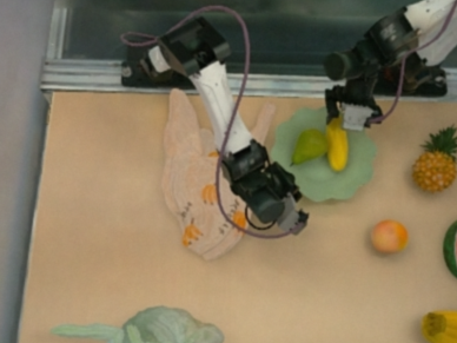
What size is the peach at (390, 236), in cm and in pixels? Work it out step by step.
Actual size ~ 7.6 cm
Opposite edges: (371, 236), (408, 236)
Size in the image = 408 - 371 = 37 px
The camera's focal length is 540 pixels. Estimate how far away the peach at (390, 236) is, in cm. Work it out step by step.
Distance = focal length * actual size / size in the image = 540 * 7.6 / 37 = 110.9 cm
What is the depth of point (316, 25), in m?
1.419
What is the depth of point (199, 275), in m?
1.231
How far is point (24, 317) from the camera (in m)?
1.216
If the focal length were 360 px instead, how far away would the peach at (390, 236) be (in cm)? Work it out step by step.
Distance = focal length * actual size / size in the image = 360 * 7.6 / 37 = 73.9 cm
